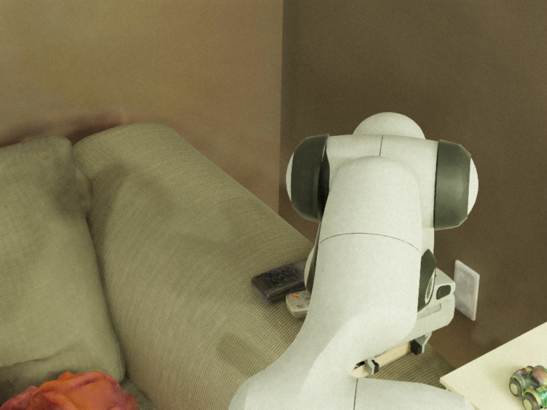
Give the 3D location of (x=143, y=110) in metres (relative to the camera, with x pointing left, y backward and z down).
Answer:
(0.287, -2.879, -0.210)

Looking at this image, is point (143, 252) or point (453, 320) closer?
point (143, 252)

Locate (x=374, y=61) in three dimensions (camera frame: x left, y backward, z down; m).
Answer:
(-0.212, -2.744, -0.302)

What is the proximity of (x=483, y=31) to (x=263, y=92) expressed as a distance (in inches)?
29.86

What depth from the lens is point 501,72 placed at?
241.9 cm

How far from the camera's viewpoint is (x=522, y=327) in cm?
259.5

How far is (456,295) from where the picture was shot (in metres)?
2.739

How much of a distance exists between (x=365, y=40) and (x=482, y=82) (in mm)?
361

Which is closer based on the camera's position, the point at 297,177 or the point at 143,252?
the point at 297,177

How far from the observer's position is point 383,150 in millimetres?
1467

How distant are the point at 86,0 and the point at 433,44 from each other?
71.2 centimetres

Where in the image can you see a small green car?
[546,388]

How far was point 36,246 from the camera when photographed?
7.547 feet

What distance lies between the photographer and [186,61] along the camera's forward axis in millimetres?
2885

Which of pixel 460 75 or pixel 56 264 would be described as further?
pixel 460 75

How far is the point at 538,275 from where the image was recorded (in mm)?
2504

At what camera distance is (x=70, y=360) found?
7.762 feet

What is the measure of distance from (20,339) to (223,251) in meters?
0.393
